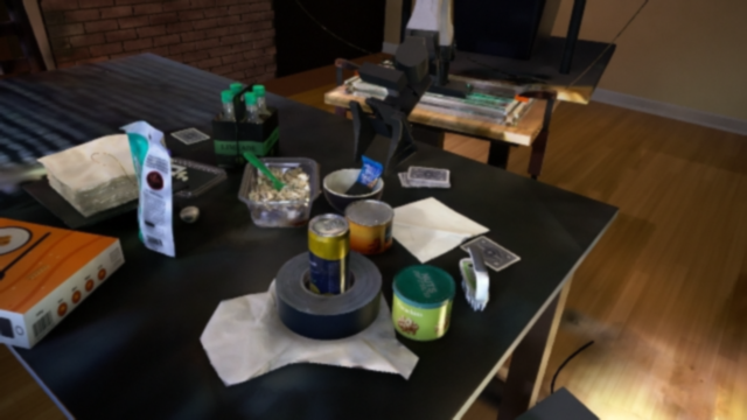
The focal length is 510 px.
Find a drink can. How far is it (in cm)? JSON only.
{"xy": [330, 277], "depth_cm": 69.7}
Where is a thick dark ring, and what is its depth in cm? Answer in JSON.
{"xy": [308, 317], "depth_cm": 68.1}
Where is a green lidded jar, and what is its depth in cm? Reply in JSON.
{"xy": [420, 328], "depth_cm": 69.4}
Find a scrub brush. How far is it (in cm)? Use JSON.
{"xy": [472, 272], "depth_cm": 79.9}
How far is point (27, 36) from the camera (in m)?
1.914
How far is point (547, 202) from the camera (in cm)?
106.2
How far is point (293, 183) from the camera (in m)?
1.010
